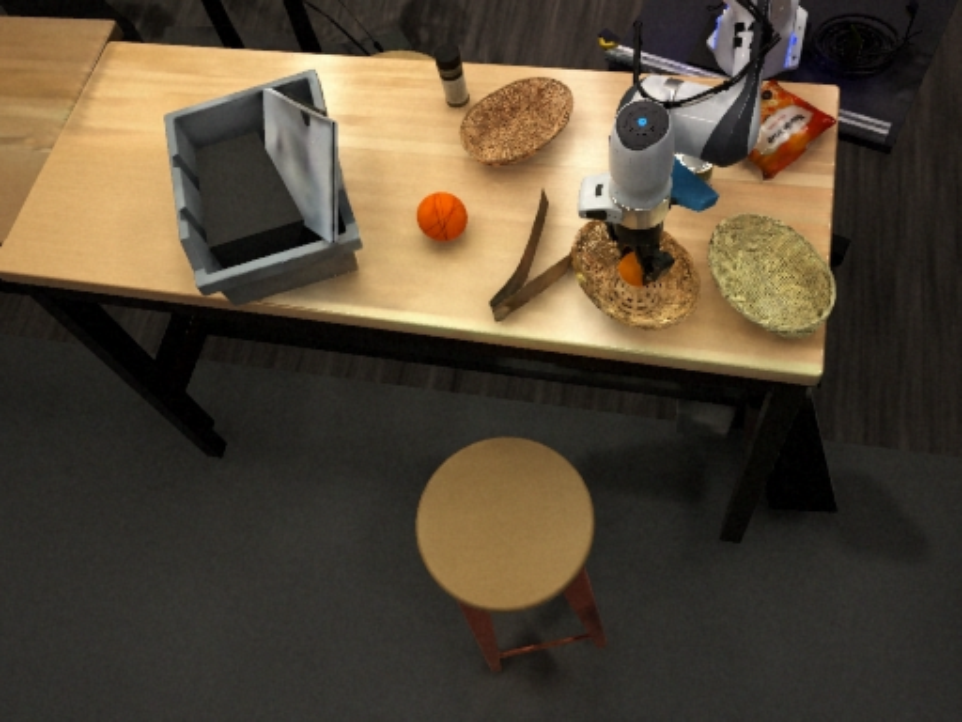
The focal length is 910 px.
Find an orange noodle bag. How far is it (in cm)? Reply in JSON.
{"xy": [790, 121], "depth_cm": 157.4}
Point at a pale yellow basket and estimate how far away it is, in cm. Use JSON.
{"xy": [739, 301], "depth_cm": 145.6}
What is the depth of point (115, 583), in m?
2.47
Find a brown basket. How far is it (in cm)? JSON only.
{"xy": [480, 156], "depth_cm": 161.3}
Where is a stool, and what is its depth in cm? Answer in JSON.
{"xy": [487, 553], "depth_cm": 164.9}
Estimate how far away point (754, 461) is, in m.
1.79
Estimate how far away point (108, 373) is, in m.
2.79
